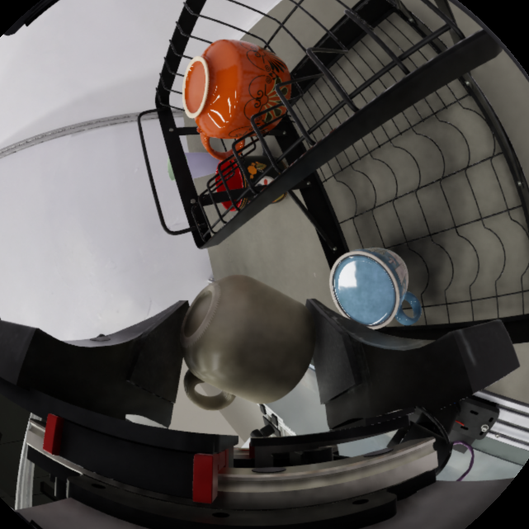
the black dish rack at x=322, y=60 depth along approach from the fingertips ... 29 centimeters
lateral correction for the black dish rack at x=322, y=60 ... Right
